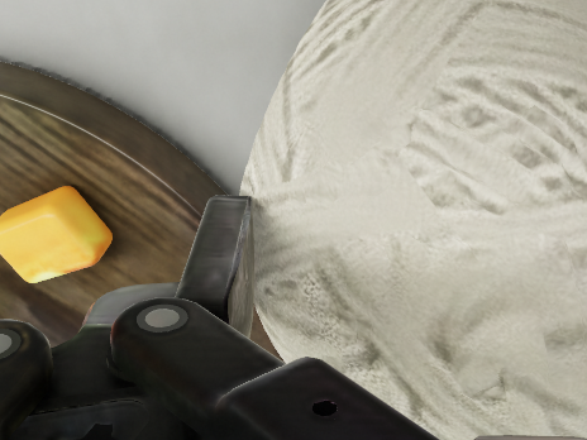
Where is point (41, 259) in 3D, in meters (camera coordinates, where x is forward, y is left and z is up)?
(0.202, 0.054, -0.008)

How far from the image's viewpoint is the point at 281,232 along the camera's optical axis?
0.473 feet

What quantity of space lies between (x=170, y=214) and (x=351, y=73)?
0.078 meters

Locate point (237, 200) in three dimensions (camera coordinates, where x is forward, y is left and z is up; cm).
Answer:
(14.8, 0.9, 0.3)

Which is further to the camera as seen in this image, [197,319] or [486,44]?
[486,44]

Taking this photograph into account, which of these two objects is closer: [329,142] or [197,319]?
[197,319]

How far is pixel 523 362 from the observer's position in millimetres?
134

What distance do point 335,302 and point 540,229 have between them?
0.033 m

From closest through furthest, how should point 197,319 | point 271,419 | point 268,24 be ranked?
point 271,419 → point 197,319 → point 268,24

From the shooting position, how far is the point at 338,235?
0.448 feet

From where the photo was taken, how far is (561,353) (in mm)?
133

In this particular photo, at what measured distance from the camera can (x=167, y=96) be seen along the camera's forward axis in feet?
0.676

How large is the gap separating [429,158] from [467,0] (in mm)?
25

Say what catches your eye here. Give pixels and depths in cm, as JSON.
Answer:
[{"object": "small orange toy", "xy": [76, 243], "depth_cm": 19.8}]

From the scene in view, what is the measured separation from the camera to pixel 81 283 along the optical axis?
0.219 meters

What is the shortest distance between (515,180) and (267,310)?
1.97 inches

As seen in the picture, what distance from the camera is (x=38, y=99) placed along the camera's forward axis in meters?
0.198

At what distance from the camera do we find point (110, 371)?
11.1 centimetres
